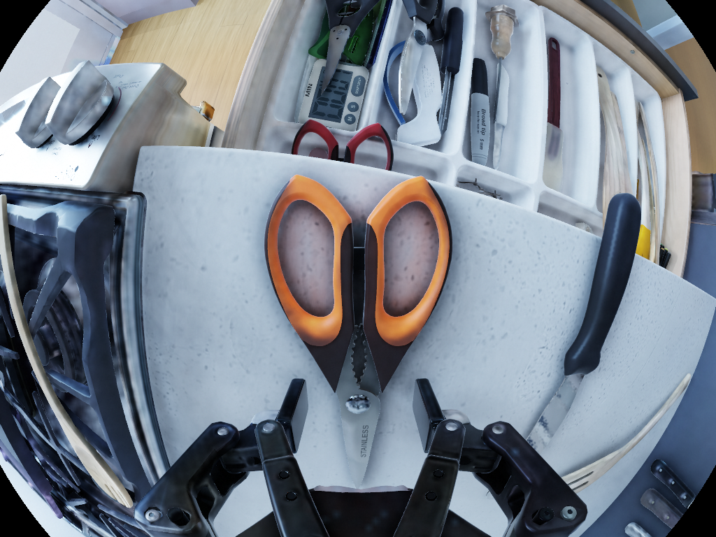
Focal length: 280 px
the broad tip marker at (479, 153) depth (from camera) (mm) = 264
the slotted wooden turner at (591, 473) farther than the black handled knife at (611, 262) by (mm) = 43
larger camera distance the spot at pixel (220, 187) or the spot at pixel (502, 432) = spot at pixel (220, 187)
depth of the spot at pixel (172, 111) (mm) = 154
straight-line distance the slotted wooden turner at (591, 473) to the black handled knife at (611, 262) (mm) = 251
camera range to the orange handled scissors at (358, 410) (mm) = 148
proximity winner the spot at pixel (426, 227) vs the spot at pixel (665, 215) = spot at pixel (426, 227)
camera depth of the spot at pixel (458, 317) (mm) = 150
